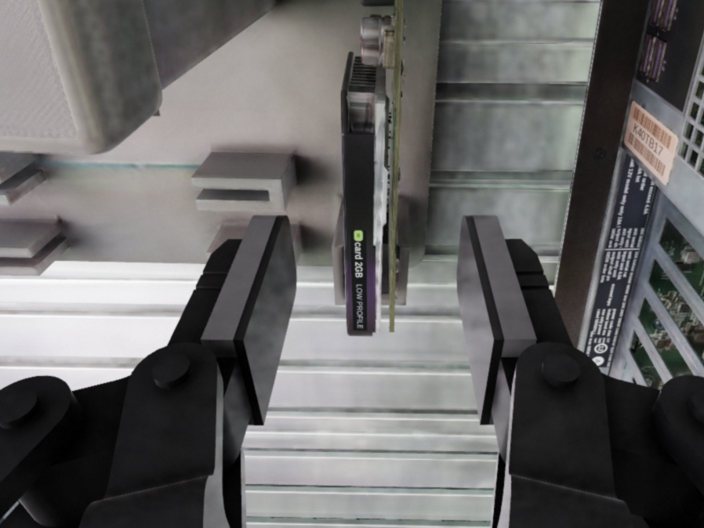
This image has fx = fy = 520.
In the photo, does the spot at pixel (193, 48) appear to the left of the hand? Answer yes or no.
Yes.
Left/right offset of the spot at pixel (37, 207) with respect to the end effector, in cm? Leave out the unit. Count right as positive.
-15.9
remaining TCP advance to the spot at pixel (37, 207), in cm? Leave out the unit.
11.4
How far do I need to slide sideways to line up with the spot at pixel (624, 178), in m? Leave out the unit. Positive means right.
0.099
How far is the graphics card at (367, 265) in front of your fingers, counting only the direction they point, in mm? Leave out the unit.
39
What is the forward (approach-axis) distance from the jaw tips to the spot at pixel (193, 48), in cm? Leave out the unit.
3.2
